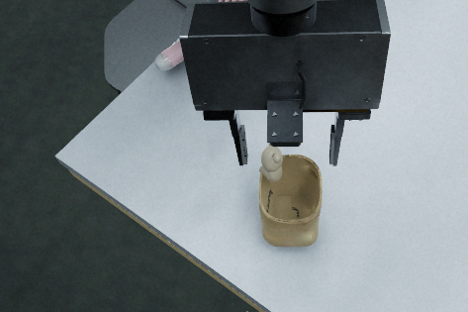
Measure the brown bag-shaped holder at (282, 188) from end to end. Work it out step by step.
True size ≈ 9.5 cm
Edge pixels: (290, 154), (290, 246)
Size in the image = 246 − 154 = 92 px
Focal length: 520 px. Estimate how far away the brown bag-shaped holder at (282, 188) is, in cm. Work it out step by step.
Distance from the camera = focal length × true size ÷ size in the image = 520 × 9.5 ÷ 92 = 53.7 cm
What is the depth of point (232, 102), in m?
0.409
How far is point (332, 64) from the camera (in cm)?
37.5
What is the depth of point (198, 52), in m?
0.375
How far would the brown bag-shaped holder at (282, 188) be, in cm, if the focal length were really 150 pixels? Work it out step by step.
Distance from the camera = focal length × true size ÷ size in the image = 150 × 9.5 ÷ 92 = 15.5 cm
